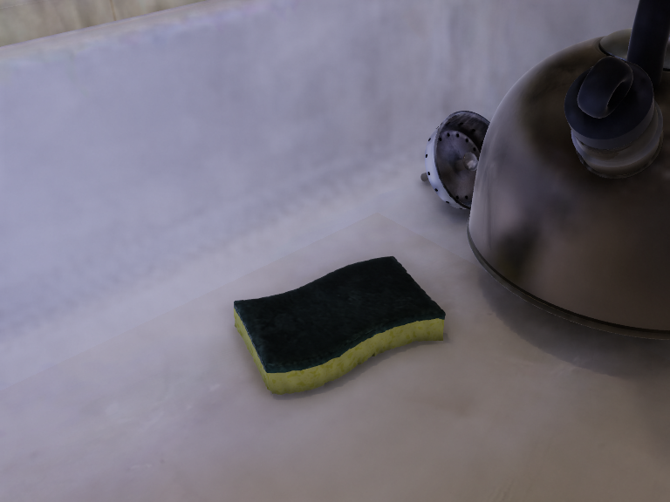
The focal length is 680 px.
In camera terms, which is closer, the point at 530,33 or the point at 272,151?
the point at 272,151

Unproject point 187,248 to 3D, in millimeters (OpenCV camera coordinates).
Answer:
(-107, -2, 494)

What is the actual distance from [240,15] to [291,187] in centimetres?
13.8

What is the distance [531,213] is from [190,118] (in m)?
0.243

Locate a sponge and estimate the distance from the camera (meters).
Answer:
(382, 310), 0.406 meters

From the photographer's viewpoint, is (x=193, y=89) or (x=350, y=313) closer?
(x=350, y=313)

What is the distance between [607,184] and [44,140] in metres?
0.324

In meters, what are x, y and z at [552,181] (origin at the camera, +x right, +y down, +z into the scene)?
(0.115, -0.037, 0.360)

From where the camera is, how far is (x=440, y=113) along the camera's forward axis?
2.094ft

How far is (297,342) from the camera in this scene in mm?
383

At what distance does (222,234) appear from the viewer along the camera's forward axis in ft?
1.675

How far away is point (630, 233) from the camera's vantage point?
34.4cm

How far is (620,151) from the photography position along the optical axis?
304 millimetres

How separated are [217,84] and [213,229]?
0.345 feet

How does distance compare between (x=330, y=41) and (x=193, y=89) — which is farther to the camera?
(x=330, y=41)

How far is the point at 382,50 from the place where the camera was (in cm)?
57.3

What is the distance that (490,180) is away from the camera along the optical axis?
404 mm

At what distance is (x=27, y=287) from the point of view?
1.416 feet
